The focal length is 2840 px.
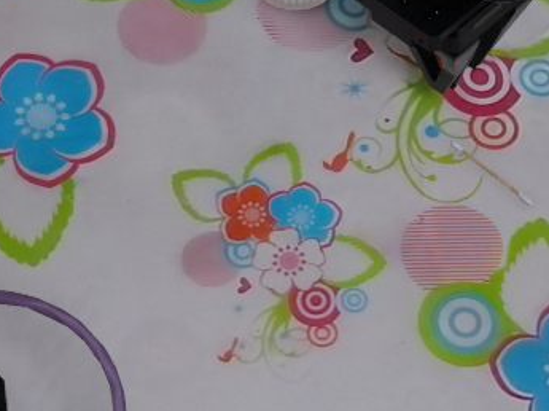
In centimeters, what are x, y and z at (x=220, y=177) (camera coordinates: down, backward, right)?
(-1.7, -168.4, -3.2)

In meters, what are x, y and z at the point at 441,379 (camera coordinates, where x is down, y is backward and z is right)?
(0.098, -1.600, 0.094)

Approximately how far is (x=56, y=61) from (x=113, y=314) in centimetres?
18.9

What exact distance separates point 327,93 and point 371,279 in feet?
0.452

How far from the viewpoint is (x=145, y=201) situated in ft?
5.494

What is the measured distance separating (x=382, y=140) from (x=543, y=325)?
159 millimetres

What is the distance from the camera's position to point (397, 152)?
1693 millimetres

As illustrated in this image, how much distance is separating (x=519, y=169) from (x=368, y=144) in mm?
91

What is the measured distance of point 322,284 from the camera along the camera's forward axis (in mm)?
1639

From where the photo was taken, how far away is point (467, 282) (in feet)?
5.374

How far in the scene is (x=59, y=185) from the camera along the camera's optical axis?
1682 millimetres

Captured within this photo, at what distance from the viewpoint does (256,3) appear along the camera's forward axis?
175.9 centimetres

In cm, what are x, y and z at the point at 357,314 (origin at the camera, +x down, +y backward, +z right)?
(6.2, -162.6, 4.7)

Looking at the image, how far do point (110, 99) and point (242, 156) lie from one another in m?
0.091

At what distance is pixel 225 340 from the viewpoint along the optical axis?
1.618m

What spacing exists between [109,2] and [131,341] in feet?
0.819

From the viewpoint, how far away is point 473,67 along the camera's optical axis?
5.440 ft

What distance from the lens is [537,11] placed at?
175.3 cm
